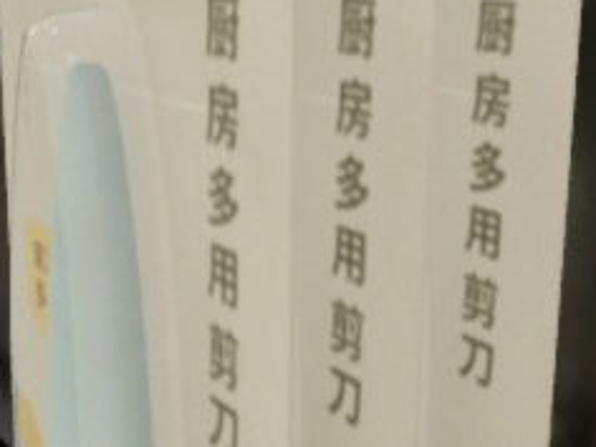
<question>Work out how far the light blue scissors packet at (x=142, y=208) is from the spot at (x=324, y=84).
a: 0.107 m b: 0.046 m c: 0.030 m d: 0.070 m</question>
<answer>c</answer>
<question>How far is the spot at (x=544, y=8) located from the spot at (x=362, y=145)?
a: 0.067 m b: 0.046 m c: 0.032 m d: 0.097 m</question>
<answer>c</answer>
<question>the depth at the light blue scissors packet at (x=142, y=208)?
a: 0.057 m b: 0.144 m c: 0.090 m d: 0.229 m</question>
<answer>b</answer>
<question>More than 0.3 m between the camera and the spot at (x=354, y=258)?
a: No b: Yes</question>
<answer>a</answer>
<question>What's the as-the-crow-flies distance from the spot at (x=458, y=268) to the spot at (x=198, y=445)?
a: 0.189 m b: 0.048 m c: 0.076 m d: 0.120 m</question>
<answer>b</answer>
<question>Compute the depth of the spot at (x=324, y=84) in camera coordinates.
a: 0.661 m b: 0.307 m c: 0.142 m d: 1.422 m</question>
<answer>c</answer>
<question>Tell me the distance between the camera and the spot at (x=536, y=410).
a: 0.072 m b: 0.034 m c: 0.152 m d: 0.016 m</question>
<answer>c</answer>
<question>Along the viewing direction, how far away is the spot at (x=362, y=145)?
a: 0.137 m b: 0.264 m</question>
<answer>a</answer>
